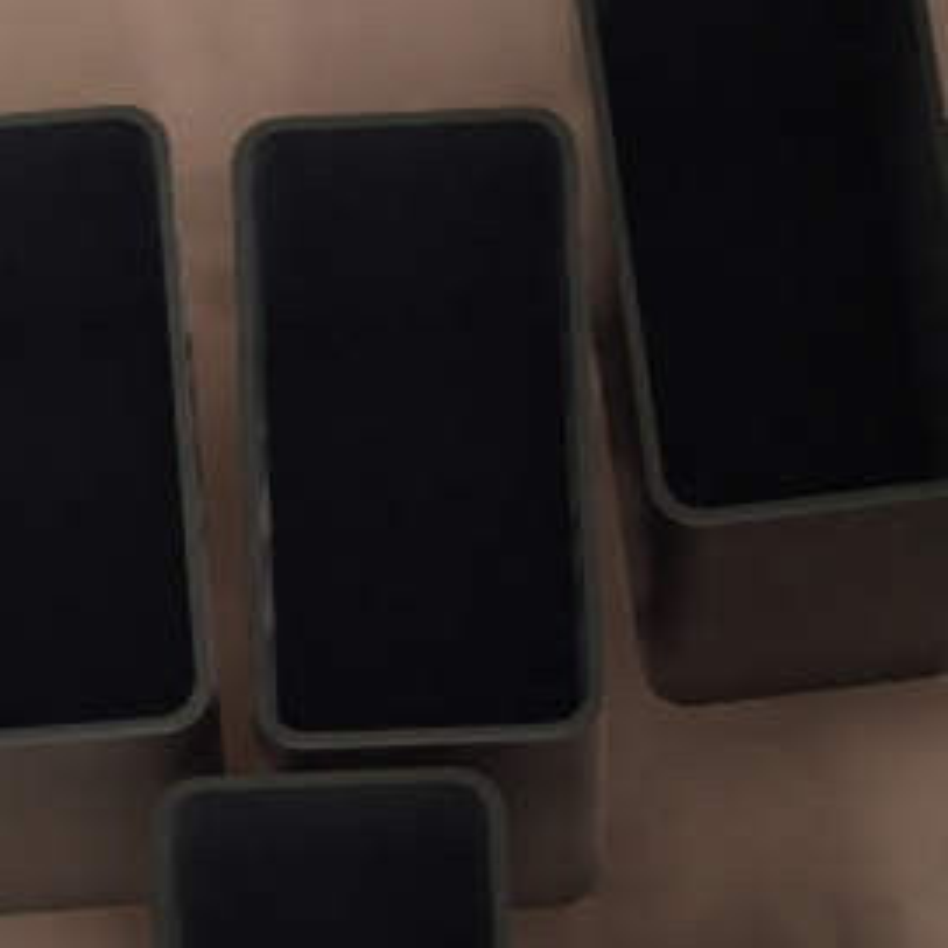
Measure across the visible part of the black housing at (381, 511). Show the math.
Physical size ≈ 2.8 cm
Edge pixels: (245, 517), (593, 504)
Size in pixels = sqrt((593 - 245)^2 + (517 - 504)^2) = 348 px
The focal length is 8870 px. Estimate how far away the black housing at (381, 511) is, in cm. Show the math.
Depth = focal length * physical size / size in pixels = 8870 * 2.8 / 348 = 71.4 cm
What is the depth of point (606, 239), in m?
0.737
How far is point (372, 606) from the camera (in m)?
0.769
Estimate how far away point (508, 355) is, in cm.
77.6
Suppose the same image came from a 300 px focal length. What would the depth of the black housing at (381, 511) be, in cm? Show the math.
Depth = focal length * physical size / size in pixels = 300 * 2.8 / 348 = 2.4 cm
